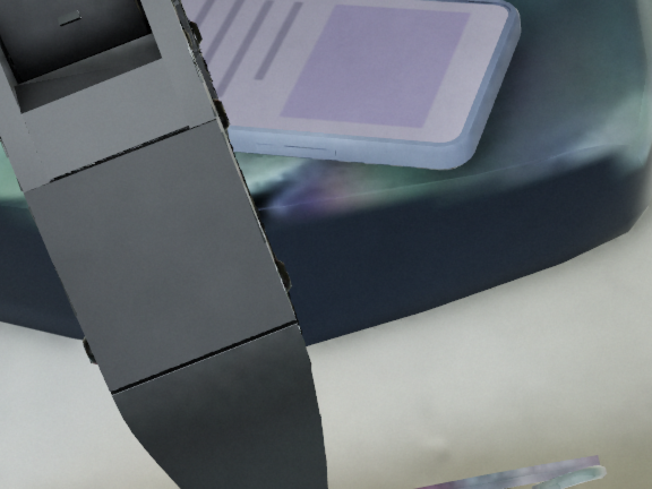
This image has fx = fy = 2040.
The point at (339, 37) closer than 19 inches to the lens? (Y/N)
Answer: N
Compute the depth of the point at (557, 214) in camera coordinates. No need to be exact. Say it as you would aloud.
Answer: twenty-five inches
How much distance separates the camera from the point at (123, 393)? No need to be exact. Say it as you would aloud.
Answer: eleven inches
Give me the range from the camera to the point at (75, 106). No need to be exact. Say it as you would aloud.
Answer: ten inches
